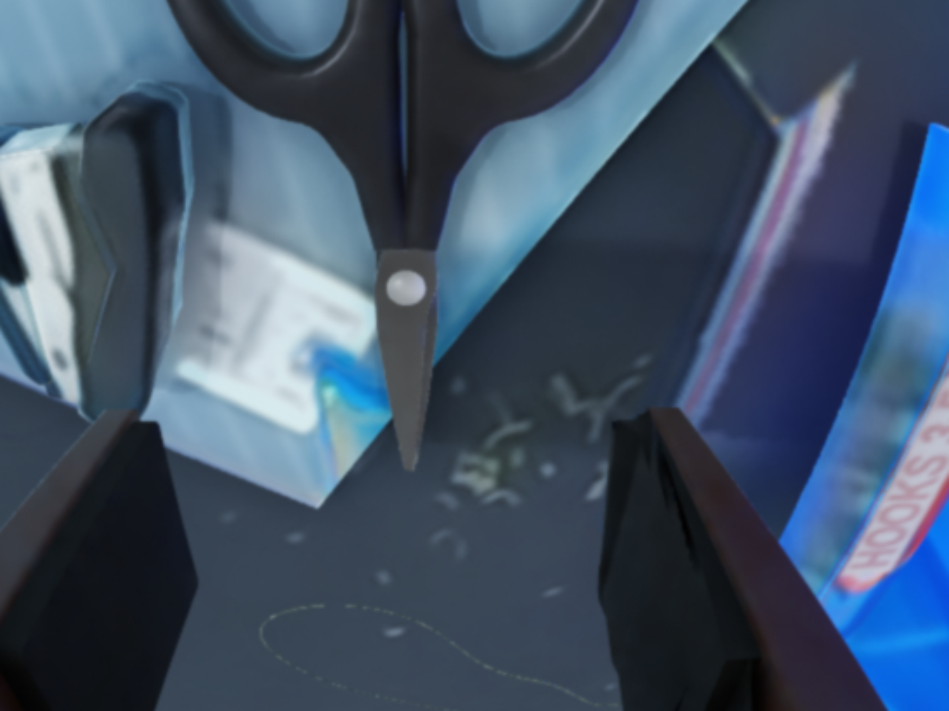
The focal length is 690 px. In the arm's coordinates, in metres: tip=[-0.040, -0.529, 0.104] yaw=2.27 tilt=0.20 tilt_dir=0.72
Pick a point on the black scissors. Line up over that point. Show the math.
Black scissors: at (450, 65)
Where the gripper would land: (400, 310)
Offset right in the image ≈ 0.008 m
Offset up in the image ≈ 0.040 m
Image right, in the arm's axes = (cos(yaw), sin(yaw)) = (cos(2.27), sin(2.27)) = (-0.644, 0.765)
Image up, in the arm's axes = (-sin(yaw), cos(yaw)) = (-0.765, -0.644)
Move = offset right × image right + offset up × image up = 0.008 × (-0.644, 0.765) + 0.040 × (-0.765, -0.644) = (-0.036, -0.020) m
New position = tip + move = (-0.040, -0.529) + (-0.036, -0.020) = (-0.076, -0.549) m
Length of the move = √((-0.036)² + (-0.020)²) = 0.041 m
Lined up to begin with (within 0.02 m)? 0.041 ≥ 0.02, so no
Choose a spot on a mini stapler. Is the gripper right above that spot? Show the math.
Mini stapler: at (58, 295)
Where the gripper would land: (400, 310)
Offset right in the image ≈ -0.056 m
Offset up in the image ≈ 0.010 m
Image right, in the arm's axes = (cos(yaw), sin(yaw)) = (cos(2.27), sin(2.27)) = (-0.644, 0.765)
Image up, in the arm's axes = (-sin(yaw), cos(yaw)) = (-0.765, -0.644)
Move = offset right × image right + offset up × image up = -0.056 × (-0.644, 0.765) + 0.010 × (-0.765, -0.644) = (0.028, -0.049) m
New position = tip + move = (-0.040, -0.529) + (0.028, -0.049) = (-0.012, -0.578) m
Length of the move = √(0.028² + (-0.049)²) = 0.056 m
Lined up (within 0.02 m)? 0.056 ≥ 0.02, so no
